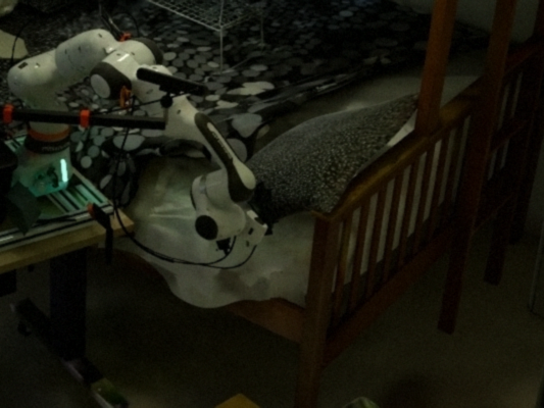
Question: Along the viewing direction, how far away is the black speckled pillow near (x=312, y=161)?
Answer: 4.04 metres

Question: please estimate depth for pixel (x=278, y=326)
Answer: 4.25 metres

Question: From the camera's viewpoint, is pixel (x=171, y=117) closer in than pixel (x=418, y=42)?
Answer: yes

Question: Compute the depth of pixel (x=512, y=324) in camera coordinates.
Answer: 5.13 metres

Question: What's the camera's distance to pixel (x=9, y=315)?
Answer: 4.93 metres

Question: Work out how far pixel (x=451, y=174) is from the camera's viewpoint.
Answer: 4.70 metres

